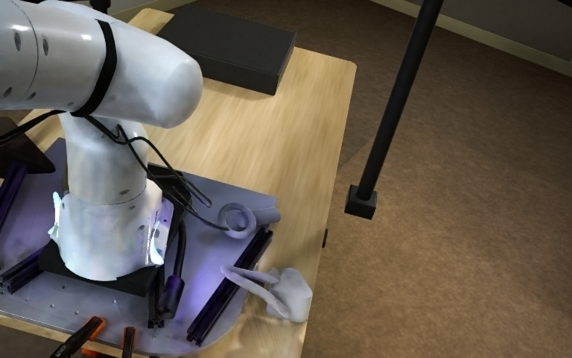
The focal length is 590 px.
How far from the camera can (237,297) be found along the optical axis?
99.5 centimetres

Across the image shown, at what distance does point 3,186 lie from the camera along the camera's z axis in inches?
41.42

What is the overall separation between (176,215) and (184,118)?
347 mm

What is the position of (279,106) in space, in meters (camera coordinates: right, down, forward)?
(-0.016, -0.188, 1.539)

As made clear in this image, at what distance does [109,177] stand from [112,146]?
45mm

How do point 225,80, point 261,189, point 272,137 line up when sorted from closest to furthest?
point 261,189 → point 272,137 → point 225,80

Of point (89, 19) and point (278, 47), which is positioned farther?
point (278, 47)

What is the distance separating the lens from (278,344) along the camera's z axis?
94.7 centimetres

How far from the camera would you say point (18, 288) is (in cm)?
91.8

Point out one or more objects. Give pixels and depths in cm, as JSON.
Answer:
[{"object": "white headset", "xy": [286, 301], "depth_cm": 95.6}, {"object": "hand controller", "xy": [246, 215], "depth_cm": 110.9}]

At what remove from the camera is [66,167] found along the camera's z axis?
1.090m

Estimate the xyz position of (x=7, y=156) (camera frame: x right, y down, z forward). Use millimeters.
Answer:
(-537, -42, 1145)

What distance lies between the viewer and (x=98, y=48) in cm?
64.4

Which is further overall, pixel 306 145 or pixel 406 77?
pixel 306 145

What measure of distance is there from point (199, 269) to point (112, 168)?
29.4cm

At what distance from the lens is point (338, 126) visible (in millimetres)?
1518

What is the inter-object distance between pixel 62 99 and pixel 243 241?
0.536 m

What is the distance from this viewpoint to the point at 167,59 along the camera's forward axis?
701 millimetres
